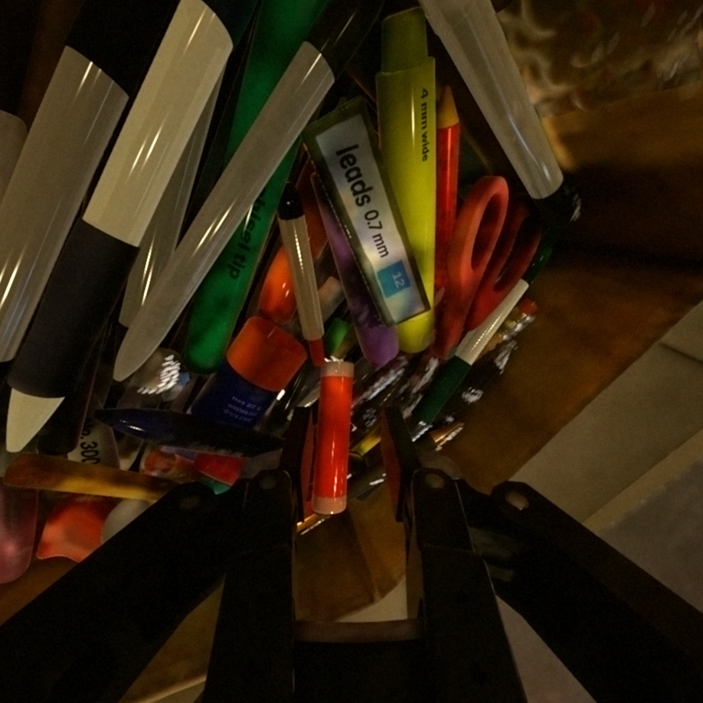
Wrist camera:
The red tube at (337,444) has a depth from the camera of 129 mm.
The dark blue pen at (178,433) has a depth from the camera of 82 mm.
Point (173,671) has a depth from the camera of 104 mm.
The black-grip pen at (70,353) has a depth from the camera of 60 mm.
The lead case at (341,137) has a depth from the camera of 72 mm.
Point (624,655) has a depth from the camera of 58 mm.
